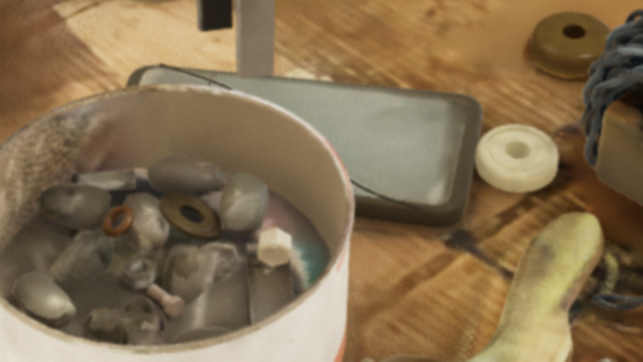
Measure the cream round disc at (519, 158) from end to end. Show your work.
Actual size ~ 3.6 cm
Edge pixels: (475, 152), (557, 164)
Size in pixels = sqrt((557 - 475)**2 + (164 - 152)**2) = 83 px
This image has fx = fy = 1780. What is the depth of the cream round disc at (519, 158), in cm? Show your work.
Depth = focal length * actual size / size in pixels = 1780 * 3.6 / 83 = 77.2 cm
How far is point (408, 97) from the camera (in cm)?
82.2
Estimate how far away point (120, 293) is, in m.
0.701
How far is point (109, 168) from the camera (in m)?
0.761
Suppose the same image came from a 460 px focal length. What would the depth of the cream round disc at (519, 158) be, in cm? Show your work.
Depth = focal length * actual size / size in pixels = 460 * 3.6 / 83 = 20.0 cm
